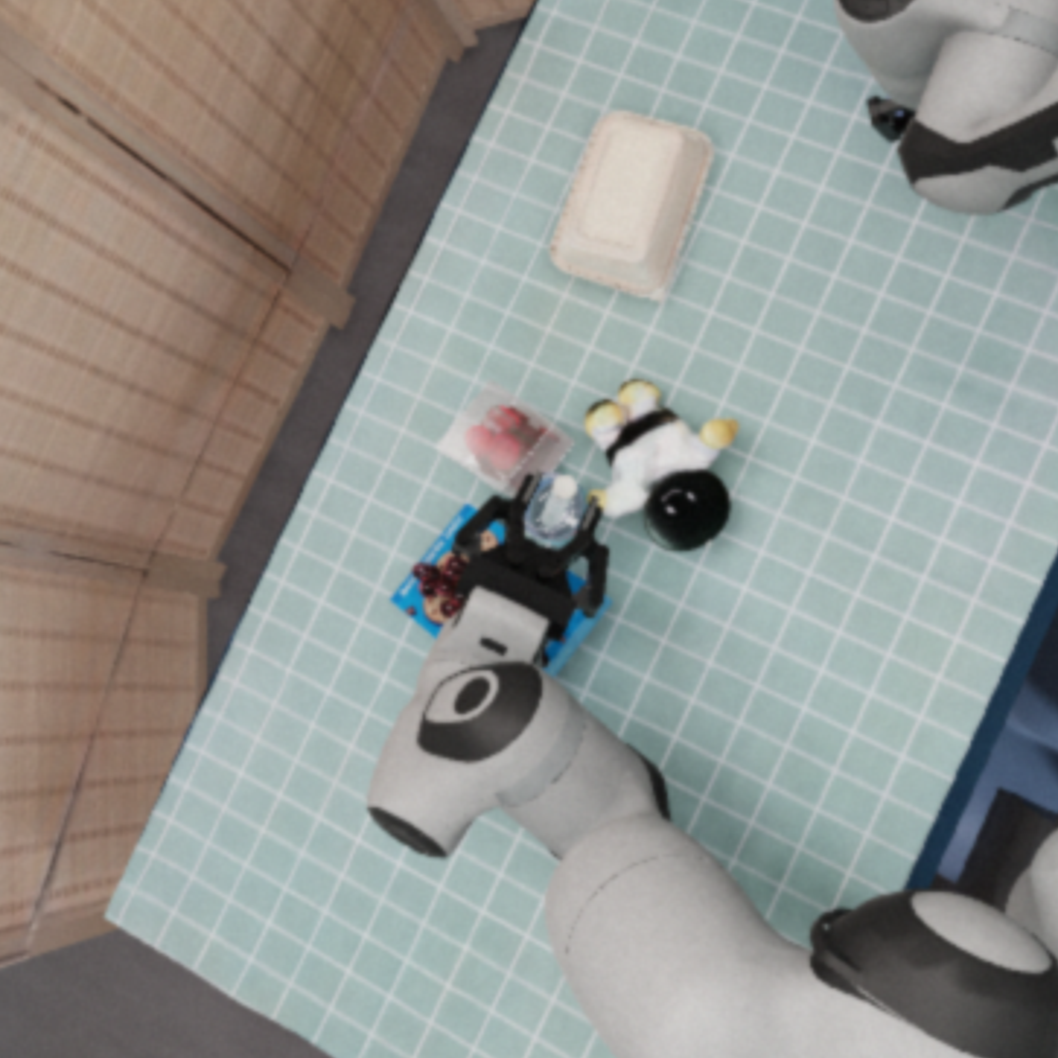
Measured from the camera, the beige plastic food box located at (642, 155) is 1.40 metres away.
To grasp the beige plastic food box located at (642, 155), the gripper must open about 0.12 metres.
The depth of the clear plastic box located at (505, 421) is 1.34 metres.
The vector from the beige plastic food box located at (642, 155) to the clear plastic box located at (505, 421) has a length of 0.30 metres.
